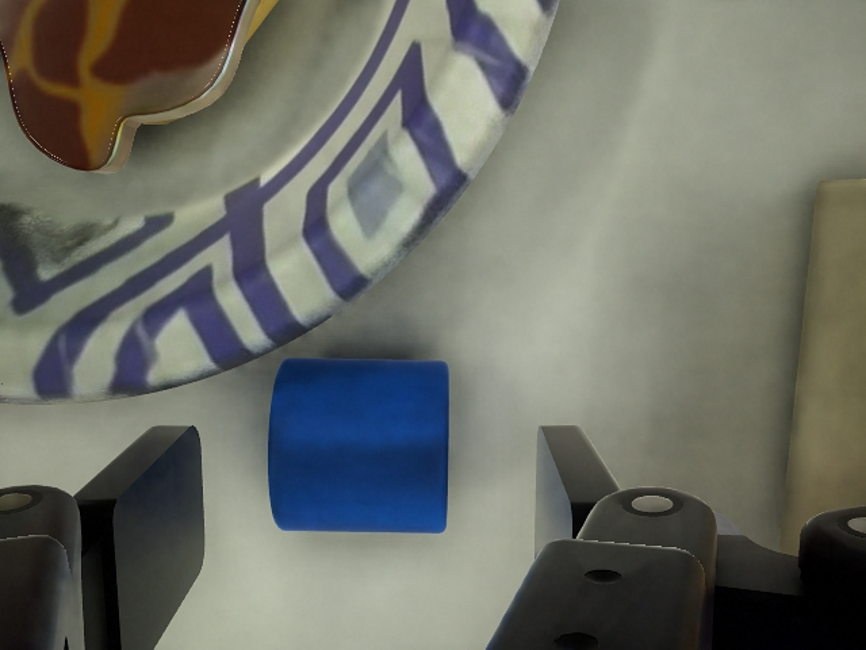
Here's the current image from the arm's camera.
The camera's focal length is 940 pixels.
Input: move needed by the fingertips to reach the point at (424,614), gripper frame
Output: 8mm right, 36mm down, 33mm forward.
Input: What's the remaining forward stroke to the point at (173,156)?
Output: 31mm.
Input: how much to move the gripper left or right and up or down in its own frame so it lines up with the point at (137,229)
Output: 39mm left, 36mm up.
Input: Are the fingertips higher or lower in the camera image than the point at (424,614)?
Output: Higher.
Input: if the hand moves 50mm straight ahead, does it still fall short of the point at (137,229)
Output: Nope.
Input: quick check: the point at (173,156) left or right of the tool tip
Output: Left.
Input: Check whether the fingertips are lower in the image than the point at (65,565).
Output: Nope.
